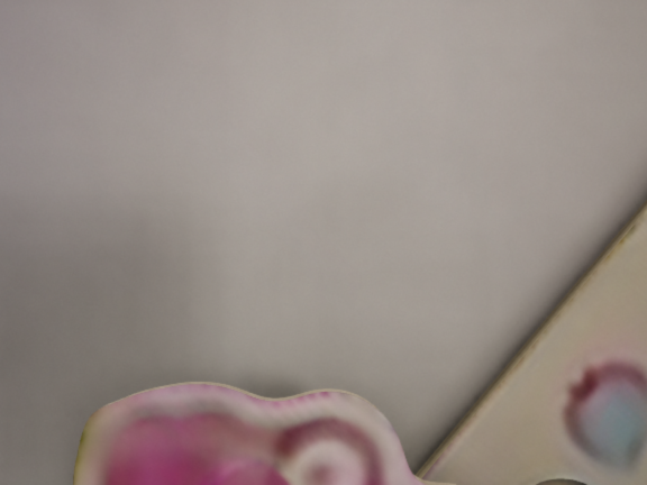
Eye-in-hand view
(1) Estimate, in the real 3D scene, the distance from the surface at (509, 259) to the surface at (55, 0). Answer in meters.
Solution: I'd say 0.095m.
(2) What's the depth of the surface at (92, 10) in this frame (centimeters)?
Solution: Its depth is about 16.9cm.
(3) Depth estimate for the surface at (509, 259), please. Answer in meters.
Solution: 0.169m or so.
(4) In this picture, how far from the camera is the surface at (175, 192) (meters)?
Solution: Around 0.168m.
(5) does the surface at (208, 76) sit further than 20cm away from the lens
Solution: nope
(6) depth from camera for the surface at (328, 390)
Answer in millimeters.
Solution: Maybe 117mm.
